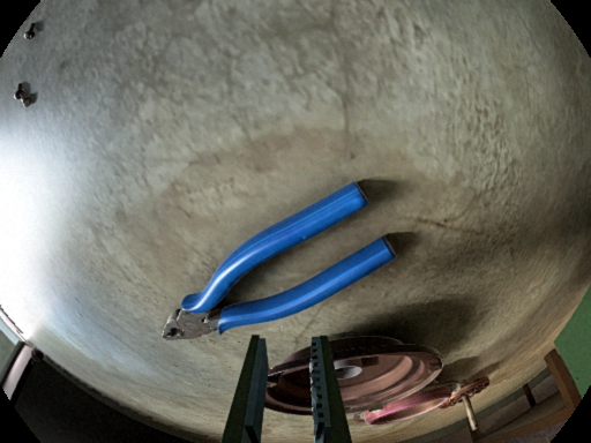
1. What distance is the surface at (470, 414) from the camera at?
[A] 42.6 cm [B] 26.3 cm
[B]
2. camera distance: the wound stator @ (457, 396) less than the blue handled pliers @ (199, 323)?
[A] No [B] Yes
[A]
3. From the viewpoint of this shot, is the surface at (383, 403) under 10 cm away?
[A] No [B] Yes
[A]
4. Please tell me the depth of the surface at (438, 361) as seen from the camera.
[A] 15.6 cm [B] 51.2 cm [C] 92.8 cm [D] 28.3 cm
[A]
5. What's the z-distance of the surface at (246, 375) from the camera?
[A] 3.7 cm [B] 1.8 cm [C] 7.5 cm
[C]
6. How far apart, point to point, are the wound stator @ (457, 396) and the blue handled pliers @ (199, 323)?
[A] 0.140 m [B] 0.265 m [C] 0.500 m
[C]
